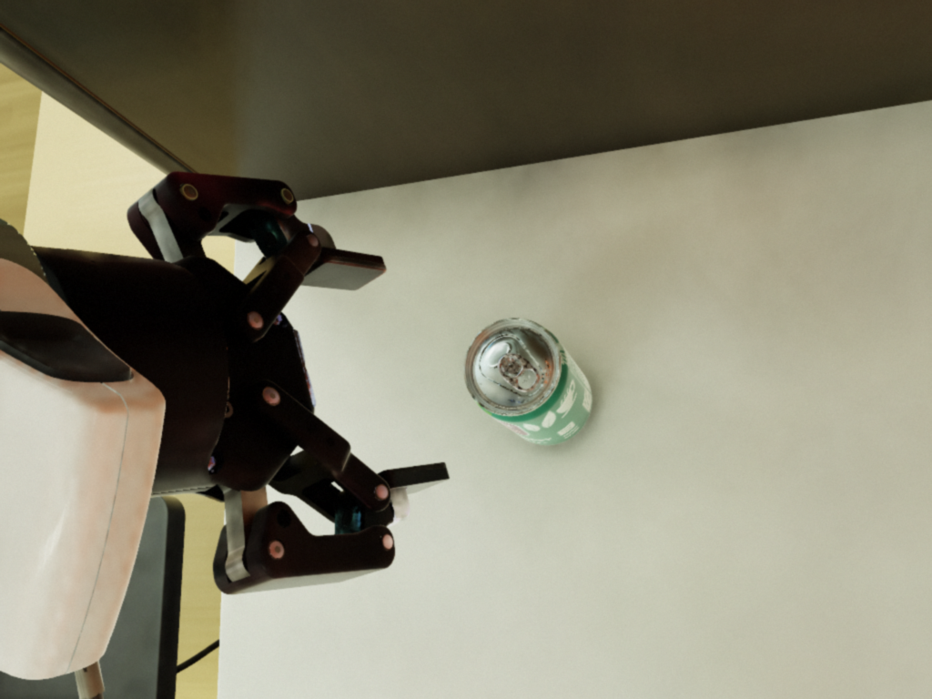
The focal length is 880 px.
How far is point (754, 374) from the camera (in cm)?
53.4
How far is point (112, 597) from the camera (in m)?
0.182
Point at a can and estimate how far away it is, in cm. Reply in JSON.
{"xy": [521, 397], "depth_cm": 46.7}
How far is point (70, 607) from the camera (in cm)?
17.5
